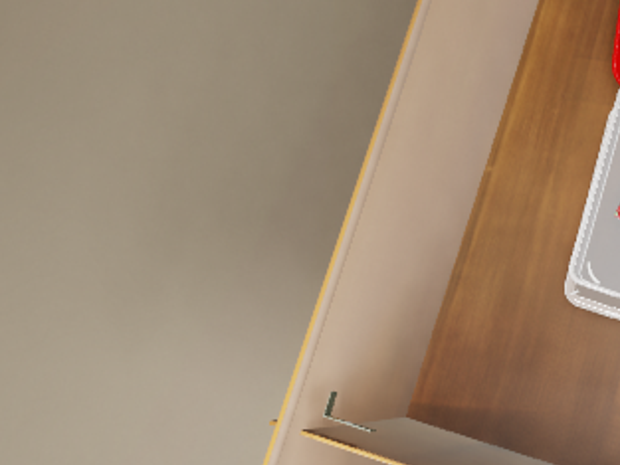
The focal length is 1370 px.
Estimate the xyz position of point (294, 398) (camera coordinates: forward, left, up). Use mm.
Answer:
(1297, 14, -155)

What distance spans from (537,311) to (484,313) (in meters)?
0.081

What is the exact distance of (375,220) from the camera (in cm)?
142.8

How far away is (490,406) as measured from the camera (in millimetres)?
2048

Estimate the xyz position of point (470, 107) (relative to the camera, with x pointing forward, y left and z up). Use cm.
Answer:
(179.9, -21.2, 16.5)

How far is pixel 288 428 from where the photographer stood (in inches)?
51.65

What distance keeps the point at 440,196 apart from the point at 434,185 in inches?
2.88

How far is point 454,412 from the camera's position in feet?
6.749

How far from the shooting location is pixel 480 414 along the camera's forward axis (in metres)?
2.049

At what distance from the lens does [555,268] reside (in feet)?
6.756

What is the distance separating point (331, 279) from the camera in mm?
1301

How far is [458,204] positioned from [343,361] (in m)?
0.527

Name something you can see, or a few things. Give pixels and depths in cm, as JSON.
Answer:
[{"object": "clear plastic bin", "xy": [617, 258], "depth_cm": 203.5}]

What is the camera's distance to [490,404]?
2049 millimetres
